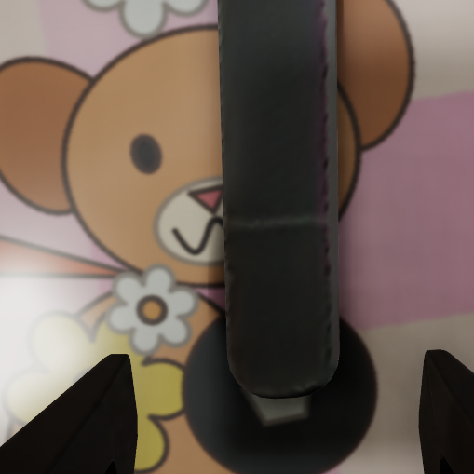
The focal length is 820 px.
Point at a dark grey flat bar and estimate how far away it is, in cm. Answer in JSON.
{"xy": [298, 207], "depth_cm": 13.9}
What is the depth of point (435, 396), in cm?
10.5
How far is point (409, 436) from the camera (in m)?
0.15
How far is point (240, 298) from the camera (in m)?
0.14
